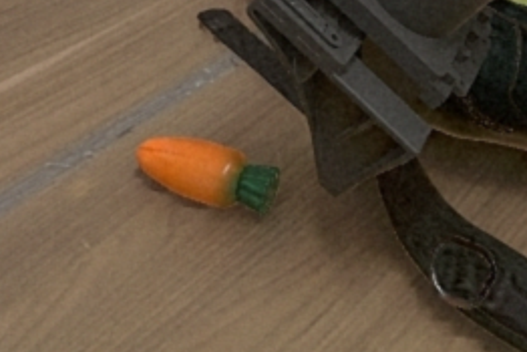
1. What's the grasp width for the toy carrot? Roughly is fine.
approx. 4 cm
2. Roughly how long would you say the toy carrot is? Roughly is fine.
approx. 9 cm
3. Guess how far the toy carrot is from the lens. Roughly is fine.
approx. 55 cm
